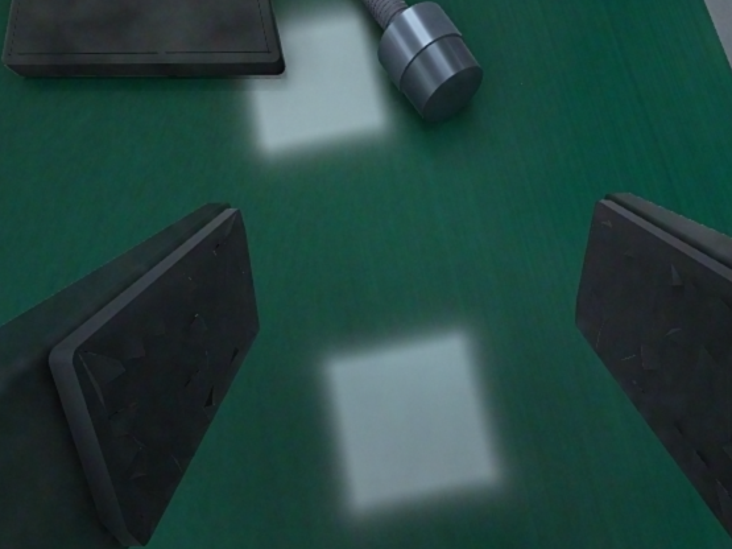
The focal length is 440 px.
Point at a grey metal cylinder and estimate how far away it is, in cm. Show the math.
Location: (412, 48)
Endpoints: (396, 17), (463, 106)
Size in pixels = sqrt((463 - 396)^2 + (106 - 17)^2) = 111 px
Physical size ≈ 4.3 cm
Depth = focal length * physical size / size in pixels = 440 * 4.3 / 111 = 17.0 cm
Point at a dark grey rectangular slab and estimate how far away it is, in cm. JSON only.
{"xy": [152, 24], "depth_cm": 19.8}
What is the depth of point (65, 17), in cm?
20.0
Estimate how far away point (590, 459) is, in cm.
16.8
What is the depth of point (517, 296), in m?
0.18
